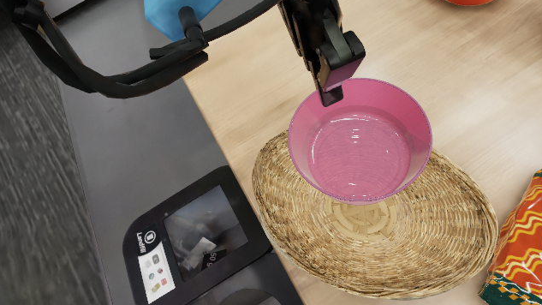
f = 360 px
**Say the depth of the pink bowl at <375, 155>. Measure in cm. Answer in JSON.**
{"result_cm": 34.1}

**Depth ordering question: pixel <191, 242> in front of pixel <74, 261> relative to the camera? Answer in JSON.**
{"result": true}

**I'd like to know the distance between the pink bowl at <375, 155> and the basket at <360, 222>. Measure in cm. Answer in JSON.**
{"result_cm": 10.0}

